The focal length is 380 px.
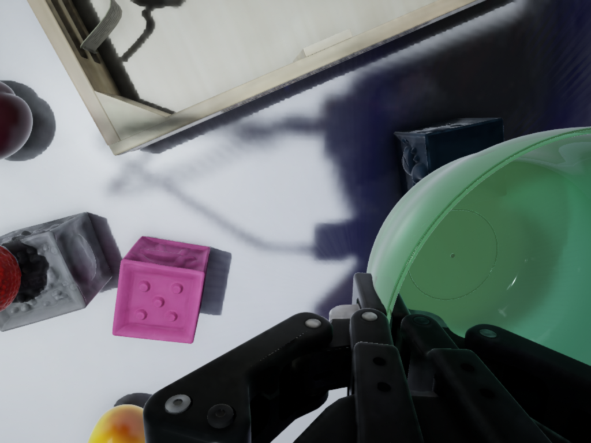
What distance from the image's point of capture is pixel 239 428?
0.249 ft

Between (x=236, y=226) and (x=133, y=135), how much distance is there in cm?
10.6

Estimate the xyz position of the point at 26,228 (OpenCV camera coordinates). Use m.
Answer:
(-0.196, 0.005, 0.278)

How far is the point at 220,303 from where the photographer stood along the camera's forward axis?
0.316 m

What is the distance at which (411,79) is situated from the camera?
289 mm

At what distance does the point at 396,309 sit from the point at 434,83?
0.222m

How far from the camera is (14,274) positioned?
213mm

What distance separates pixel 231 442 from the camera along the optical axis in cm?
7.4

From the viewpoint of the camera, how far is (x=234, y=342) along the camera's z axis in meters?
0.327

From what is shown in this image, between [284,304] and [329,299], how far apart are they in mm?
39

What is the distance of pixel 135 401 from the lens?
329mm

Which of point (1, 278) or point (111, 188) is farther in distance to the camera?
point (111, 188)

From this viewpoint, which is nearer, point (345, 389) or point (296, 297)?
point (296, 297)

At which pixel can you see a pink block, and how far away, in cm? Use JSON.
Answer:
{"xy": [160, 300], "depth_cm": 25.2}

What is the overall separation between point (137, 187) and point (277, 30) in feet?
0.500

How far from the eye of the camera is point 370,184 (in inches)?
12.06

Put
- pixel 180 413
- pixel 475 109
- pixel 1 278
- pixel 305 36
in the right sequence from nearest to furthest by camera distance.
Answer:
pixel 180 413, pixel 1 278, pixel 305 36, pixel 475 109

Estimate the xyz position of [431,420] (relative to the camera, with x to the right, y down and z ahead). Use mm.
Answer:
(30, 43, 83)
